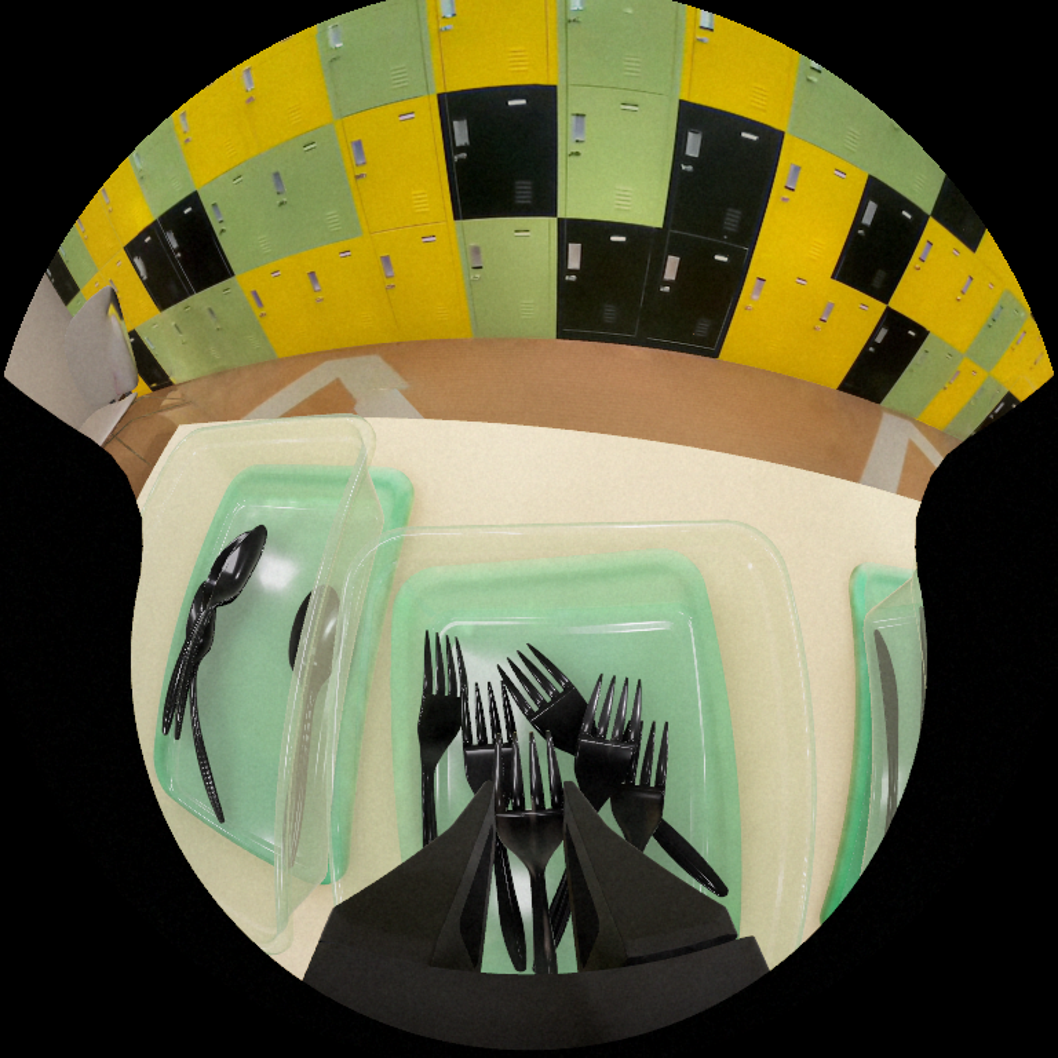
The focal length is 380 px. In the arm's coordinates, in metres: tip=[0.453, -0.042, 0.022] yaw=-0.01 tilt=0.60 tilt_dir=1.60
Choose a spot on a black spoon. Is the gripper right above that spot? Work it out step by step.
Black spoon: pixel (248, 553)
Spot straight below the gripper: (531, 777)
Offset right in the picture ~ -0.162 m
Offset up in the picture ~ 0.099 m
Picture right, in the arm's axes = (cos(yaw), sin(yaw)) = (cos(-0.01), sin(-0.01)) = (1.000, -0.010)
Picture up, in the arm's axes = (-sin(yaw), cos(yaw)) = (0.010, 1.000)
Move = offset right * picture right + offset up * picture up = -0.162 * (1.000, -0.010) + 0.099 * (0.010, 1.000) = (-0.161, 0.101) m
Goal = tip + move = (0.453, -0.042) + (-0.161, 0.101) = (0.292, 0.059) m
Length of the move = sqrt((-0.161)**2 + 0.101**2) = 0.190 m
Lined up (within 0.02 m)? 0.190 >= 0.02, so no
